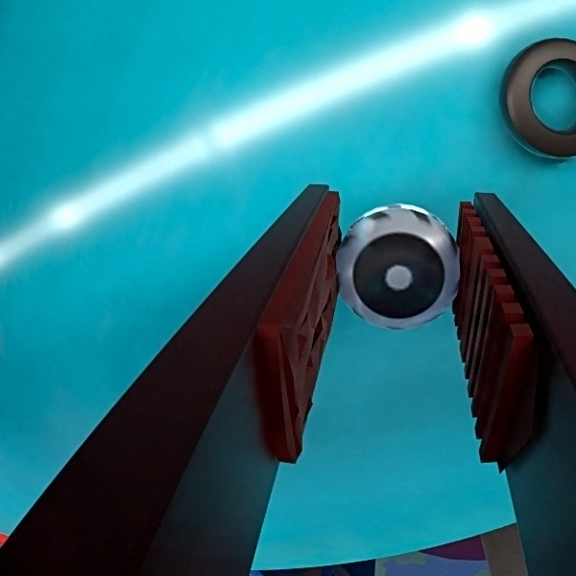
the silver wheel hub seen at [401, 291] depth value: 71mm
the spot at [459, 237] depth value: 71mm
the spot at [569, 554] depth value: 25mm
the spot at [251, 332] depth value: 39mm
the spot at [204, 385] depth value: 33mm
